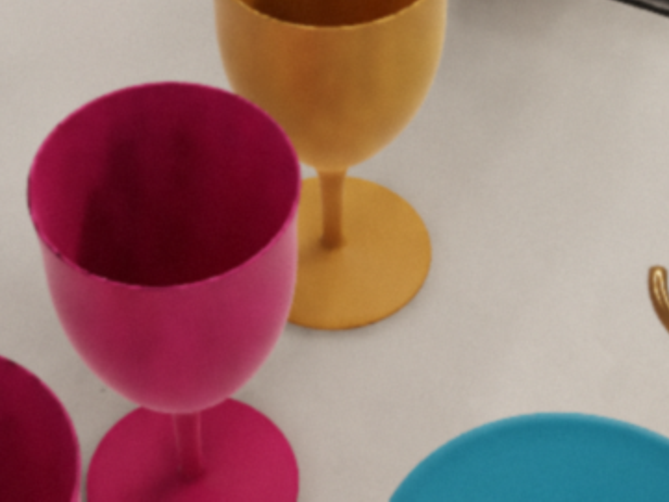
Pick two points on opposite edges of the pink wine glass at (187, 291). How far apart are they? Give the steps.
Actual size ≈ 7.6 cm
Edges: (48, 291), (294, 291)
Size in the image = 294 - 48 = 246 px
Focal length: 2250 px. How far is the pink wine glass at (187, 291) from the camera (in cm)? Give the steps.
Depth = focal length · actual size / size in the image = 2250 · 7.6 / 246 = 69.5 cm
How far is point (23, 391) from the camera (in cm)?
61.8
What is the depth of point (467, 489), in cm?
39.1
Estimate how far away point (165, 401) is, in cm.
70.6
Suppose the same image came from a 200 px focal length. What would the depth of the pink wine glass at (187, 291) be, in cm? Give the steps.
Depth = focal length · actual size / size in the image = 200 · 7.6 / 246 = 6.2 cm
